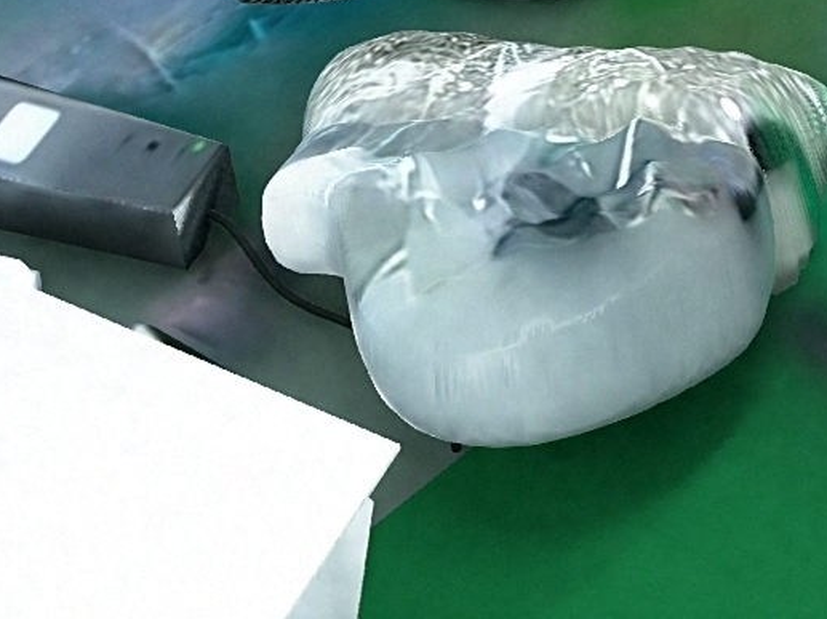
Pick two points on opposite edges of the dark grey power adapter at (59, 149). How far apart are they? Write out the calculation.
Actual span ≈ 5.8 cm
Edge pixels: (40, 238), (71, 97)
Span in the image = √((71 - 40)² + (238 - 97)²) = 144 px
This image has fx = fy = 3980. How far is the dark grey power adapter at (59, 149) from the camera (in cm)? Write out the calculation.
Distance = focal length × actual span / span in the image = 3980 × 5.8 / 144 = 160.3 cm
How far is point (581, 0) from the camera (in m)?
1.643
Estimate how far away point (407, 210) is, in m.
1.446
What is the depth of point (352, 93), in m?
1.561
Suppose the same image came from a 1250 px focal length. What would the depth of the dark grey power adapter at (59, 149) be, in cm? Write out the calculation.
Distance = focal length × actual span / span in the image = 1250 × 5.8 / 144 = 50.3 cm
